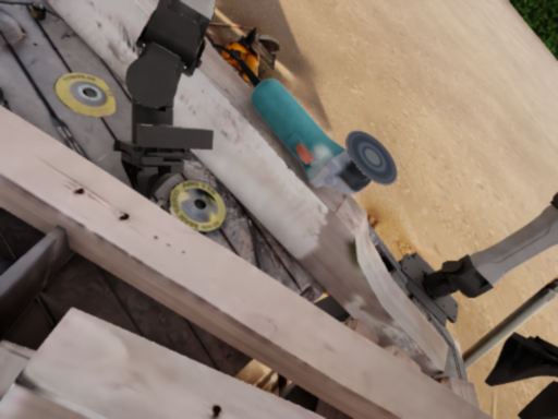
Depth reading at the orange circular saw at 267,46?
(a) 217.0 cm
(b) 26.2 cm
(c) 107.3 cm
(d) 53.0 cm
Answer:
a
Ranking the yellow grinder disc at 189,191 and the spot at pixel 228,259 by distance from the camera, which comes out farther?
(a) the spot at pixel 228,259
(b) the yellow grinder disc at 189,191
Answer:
b
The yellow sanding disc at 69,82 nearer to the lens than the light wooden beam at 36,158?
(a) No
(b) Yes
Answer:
a
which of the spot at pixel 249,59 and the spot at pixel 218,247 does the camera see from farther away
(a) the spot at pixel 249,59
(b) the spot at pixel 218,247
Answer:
a
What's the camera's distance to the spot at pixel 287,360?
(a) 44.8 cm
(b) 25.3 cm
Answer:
a
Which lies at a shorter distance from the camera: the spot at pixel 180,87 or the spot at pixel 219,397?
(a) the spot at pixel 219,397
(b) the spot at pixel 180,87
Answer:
a
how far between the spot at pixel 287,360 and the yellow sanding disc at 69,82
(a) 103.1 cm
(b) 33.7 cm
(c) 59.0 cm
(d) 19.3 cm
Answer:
c
